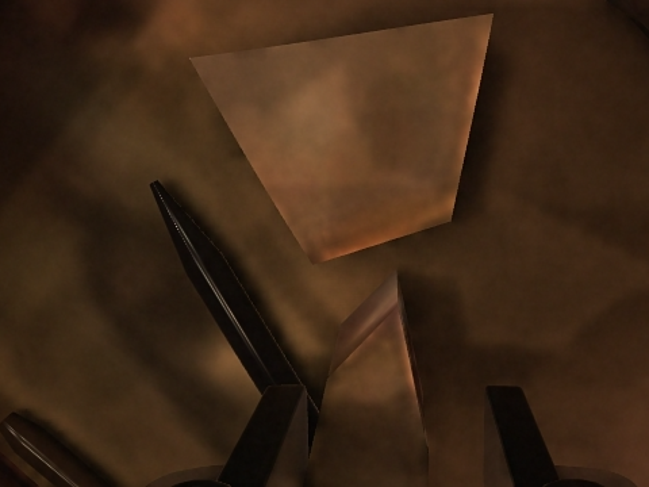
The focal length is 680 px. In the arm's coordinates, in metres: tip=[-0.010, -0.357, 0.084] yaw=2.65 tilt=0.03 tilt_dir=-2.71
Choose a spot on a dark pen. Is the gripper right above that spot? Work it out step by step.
Dark pen: at (261, 345)
Going straight down, the gripper lands at: (395, 384)
Gap right in the picture ≈ -0.029 m
Gap up in the picture ≈ 0.012 m
Picture right, in the arm's axes = (cos(yaw), sin(yaw)) = (cos(2.65), sin(2.65)) = (-0.882, 0.472)
Picture up, in the arm's axes = (-sin(yaw), cos(yaw)) = (-0.472, -0.882)
Move = gap right · picture right + gap up · picture up = -0.029 · (-0.882, 0.472) + 0.012 · (-0.472, -0.882) = (0.020, -0.024) m
New position = tip + move = (-0.010, -0.357) + (0.020, -0.024) = (0.010, -0.381) m
Distance to move = √(0.020² + (-0.024)²) = 0.031 m
Lined up (within 0.02 m)? 0.031 ≥ 0.02, so no
